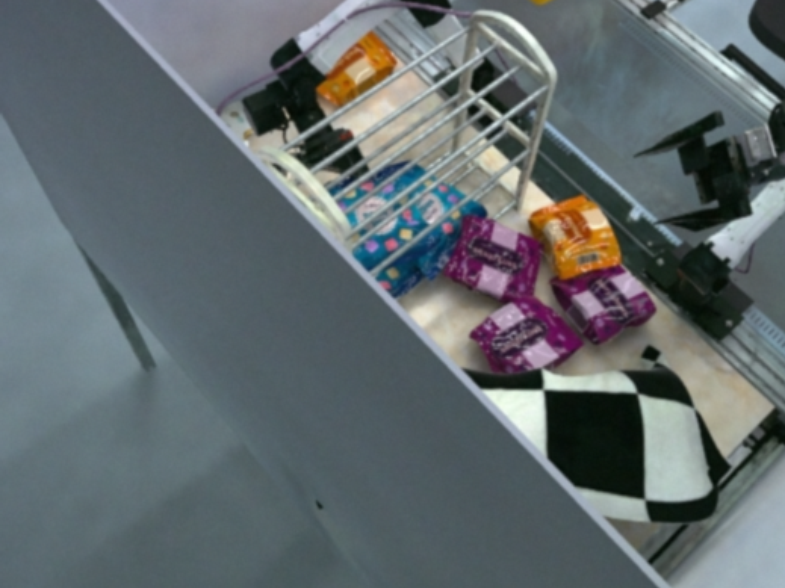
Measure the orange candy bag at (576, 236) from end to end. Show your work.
Real span ≈ 12.9 cm
Endpoints: (544, 247), (610, 226)
Apparent span = √((610 - 544)² + (247 - 226)²) = 69 px
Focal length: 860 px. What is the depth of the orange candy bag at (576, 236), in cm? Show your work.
Depth = focal length · real span / apparent span = 860 · 12.9 / 69 = 160.8 cm
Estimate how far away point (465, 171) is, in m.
1.69
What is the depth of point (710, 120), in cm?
112.1
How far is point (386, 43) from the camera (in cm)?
187.3
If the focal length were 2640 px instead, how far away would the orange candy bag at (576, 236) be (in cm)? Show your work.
Depth = focal length · real span / apparent span = 2640 · 12.9 / 69 = 493.6 cm
